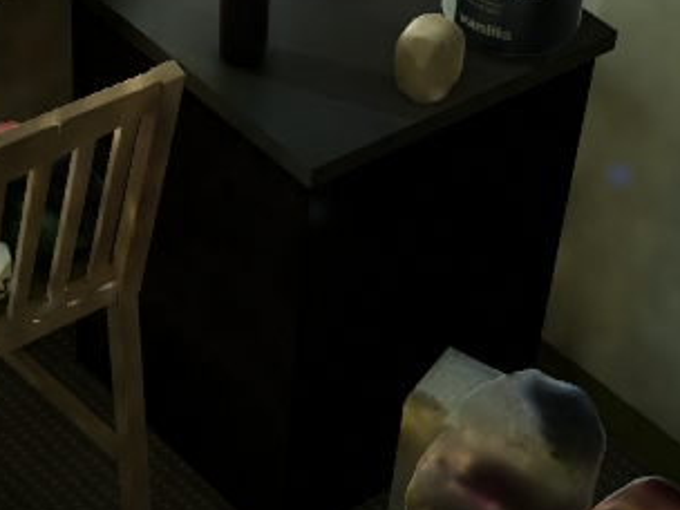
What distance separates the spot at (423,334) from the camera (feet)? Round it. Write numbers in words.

Eleven feet

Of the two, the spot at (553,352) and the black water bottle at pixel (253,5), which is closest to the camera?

The black water bottle at pixel (253,5)

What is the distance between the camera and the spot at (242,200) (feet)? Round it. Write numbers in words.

Ten feet

